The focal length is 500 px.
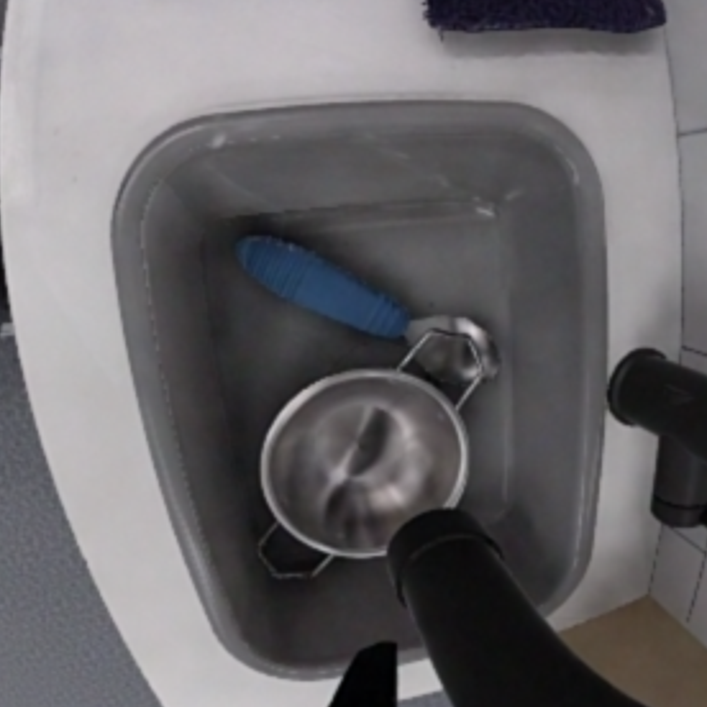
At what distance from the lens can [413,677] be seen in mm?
223

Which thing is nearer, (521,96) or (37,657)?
(521,96)

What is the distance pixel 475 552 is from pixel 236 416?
0.547 feet

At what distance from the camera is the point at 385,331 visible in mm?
231

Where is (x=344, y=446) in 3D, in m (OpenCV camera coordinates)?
(-0.005, 0.047, 0.253)

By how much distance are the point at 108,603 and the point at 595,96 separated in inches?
11.74

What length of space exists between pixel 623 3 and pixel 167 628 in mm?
325

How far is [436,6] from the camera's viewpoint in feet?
0.451

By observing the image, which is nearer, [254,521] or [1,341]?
[254,521]

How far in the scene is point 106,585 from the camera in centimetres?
18.7

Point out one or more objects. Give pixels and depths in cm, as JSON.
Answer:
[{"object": "blue handled metal spoon", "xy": [306, 272], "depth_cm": 21.5}, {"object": "silver metal container", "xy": [411, 459], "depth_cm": 25.8}, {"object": "tap lever", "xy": [705, 513], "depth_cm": 15.8}]

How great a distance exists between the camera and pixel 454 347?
24.9 cm

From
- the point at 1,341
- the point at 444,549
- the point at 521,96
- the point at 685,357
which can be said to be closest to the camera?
the point at 444,549

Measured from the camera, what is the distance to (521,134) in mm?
164

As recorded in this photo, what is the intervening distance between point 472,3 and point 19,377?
914 millimetres

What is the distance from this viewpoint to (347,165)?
180 millimetres

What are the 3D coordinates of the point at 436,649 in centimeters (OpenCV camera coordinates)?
(1.3, 5.5, 8.2)

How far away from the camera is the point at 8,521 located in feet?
2.711
